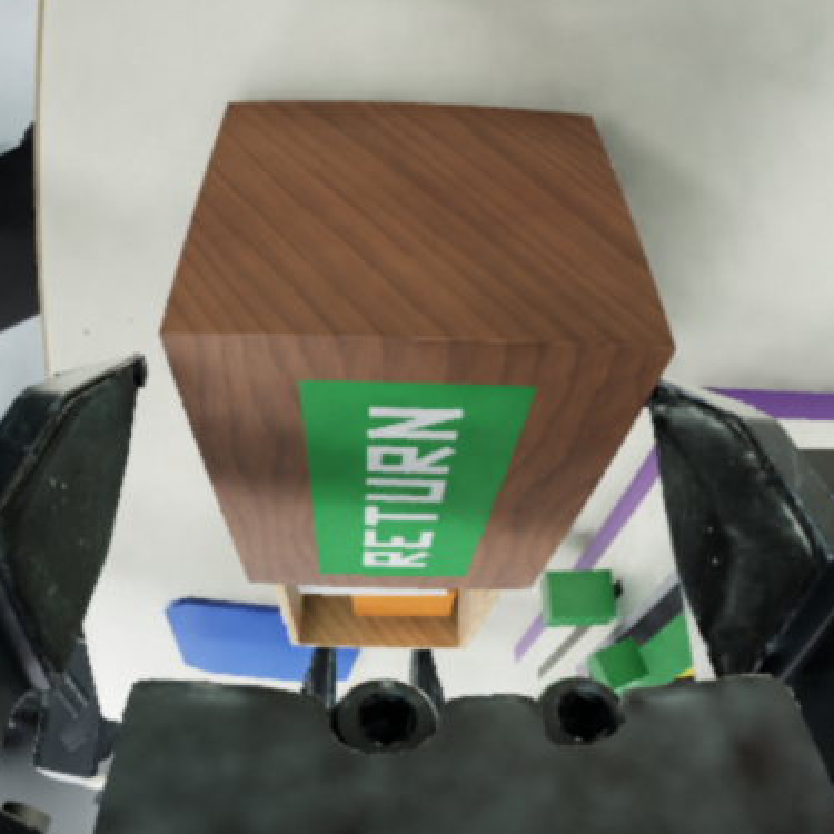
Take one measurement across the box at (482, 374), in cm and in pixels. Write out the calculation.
Physical size ≈ 6.7 cm
Edges: (171, 374), (662, 374)
Apparent size = 662 - 171 = 491 px
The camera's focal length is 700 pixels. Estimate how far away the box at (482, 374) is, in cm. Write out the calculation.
Depth = focal length × physical size / apparent size = 700 × 6.7 / 491 = 9.6 cm
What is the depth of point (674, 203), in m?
0.14
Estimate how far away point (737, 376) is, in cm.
17.9
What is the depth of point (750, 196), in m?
0.13
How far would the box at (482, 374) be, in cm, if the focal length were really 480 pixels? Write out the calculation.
Depth = focal length × physical size / apparent size = 480 × 6.7 / 491 = 6.5 cm
